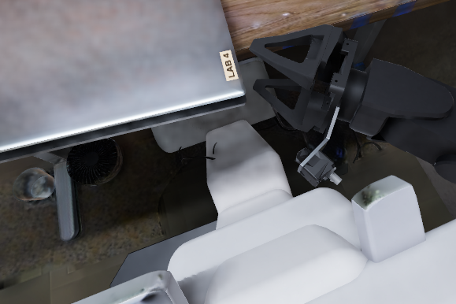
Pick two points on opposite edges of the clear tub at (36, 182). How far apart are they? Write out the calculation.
Real size ~ 13.1 cm
Opposite edges: (33, 167), (33, 199)
Size in the image = 199 - 167 = 32 px
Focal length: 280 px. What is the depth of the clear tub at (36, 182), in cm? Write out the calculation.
Distance from the camera = focal length * real size / size in the image = 280 * 13.1 / 32 = 114.6 cm
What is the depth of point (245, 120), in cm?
124.0
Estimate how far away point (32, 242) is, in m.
1.057
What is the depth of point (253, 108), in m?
1.240
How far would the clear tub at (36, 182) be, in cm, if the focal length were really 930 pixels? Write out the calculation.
Distance from the camera = focal length * real size / size in the image = 930 * 13.1 / 32 = 380.7 cm
